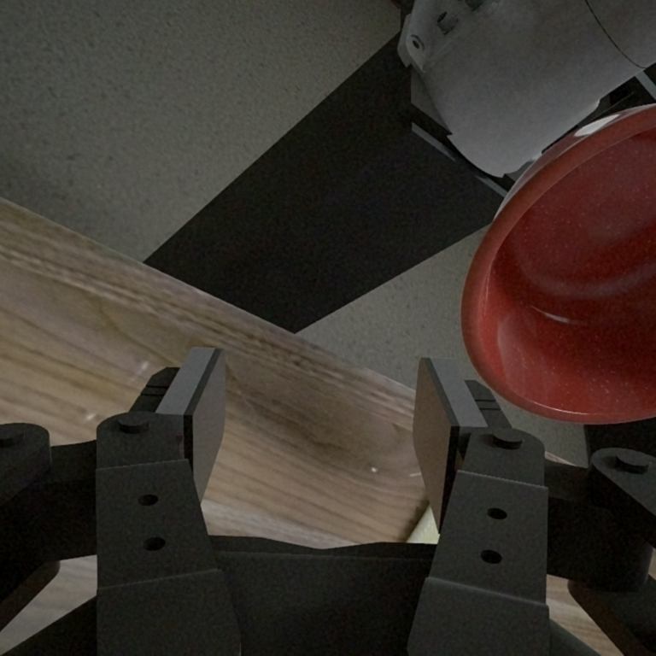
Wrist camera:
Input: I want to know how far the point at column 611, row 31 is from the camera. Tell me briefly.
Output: Roughly 50.9 centimetres.
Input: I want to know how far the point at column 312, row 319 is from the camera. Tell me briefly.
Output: Roughly 85.1 centimetres.
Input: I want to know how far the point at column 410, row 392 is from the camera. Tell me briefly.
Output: Roughly 45.5 centimetres.
